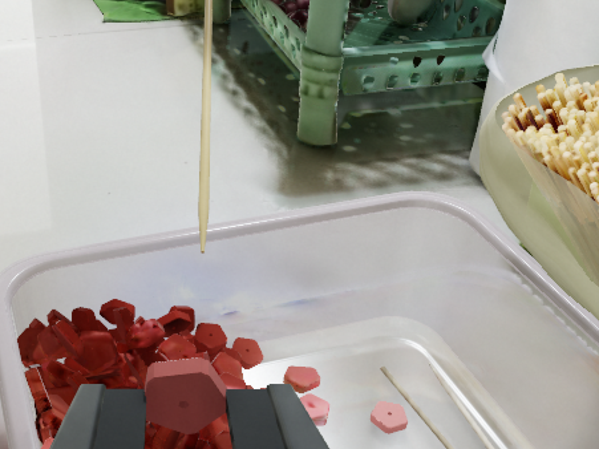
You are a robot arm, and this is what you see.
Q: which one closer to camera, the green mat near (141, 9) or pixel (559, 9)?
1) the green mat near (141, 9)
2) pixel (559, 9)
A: 2)
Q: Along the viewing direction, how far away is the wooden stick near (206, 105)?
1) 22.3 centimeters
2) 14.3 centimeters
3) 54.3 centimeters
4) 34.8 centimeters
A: 1)
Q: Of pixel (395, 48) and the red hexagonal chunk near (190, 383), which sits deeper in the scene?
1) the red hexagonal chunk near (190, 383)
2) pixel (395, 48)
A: 2)
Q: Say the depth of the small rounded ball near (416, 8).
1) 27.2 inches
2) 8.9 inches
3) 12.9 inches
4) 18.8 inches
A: 1)
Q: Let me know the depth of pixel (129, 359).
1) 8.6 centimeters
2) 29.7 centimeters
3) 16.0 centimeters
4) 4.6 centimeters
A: 2)
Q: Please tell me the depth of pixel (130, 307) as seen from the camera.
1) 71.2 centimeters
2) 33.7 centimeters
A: 2)
